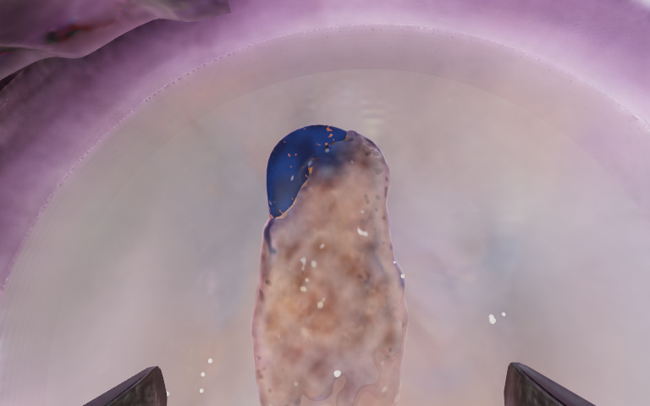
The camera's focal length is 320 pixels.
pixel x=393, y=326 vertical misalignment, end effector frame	34 millimeters down.
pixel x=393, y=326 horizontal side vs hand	Right.
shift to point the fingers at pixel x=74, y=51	95 millimeters left, then 95 millimeters up.
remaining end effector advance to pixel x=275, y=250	83 millimeters.
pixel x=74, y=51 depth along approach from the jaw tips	57 millimeters.
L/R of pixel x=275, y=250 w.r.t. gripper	Left.
